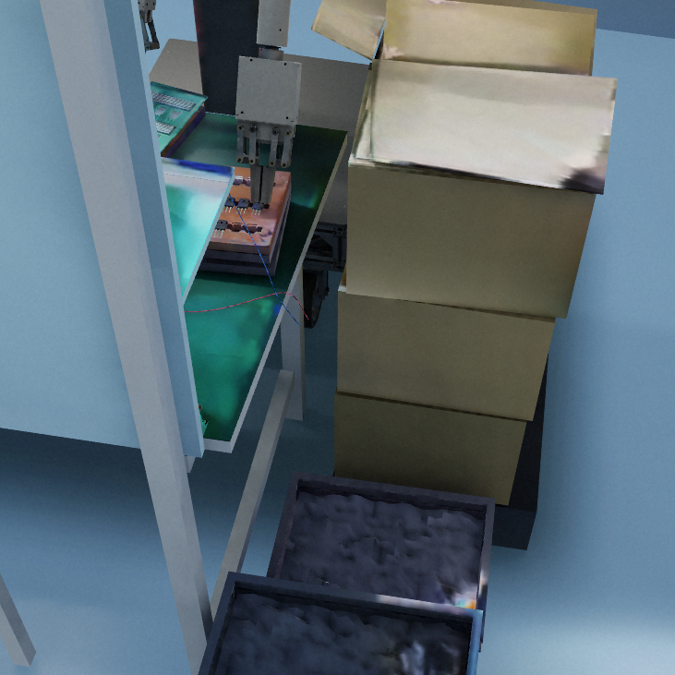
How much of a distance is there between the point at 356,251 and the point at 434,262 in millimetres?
123

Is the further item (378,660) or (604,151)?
(378,660)

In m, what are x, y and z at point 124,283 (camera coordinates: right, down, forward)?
(-0.233, -0.059, 1.185)

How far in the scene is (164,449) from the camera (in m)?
1.407

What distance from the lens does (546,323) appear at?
1.697 m

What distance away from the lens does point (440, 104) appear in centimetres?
161.7

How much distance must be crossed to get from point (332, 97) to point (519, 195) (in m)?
1.120

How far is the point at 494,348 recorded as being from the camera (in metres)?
1.765

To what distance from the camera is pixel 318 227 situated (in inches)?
88.94

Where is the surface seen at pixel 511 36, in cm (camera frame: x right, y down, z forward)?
(28.6, -49.7, 172.6)

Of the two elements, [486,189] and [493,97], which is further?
[493,97]

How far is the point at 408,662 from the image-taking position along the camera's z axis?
1.696 m

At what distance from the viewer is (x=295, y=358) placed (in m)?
2.253

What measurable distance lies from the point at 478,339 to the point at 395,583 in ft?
1.622

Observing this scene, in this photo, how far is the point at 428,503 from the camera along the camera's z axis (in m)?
2.030

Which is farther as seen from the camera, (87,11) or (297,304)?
(297,304)

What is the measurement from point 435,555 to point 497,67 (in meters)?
0.889
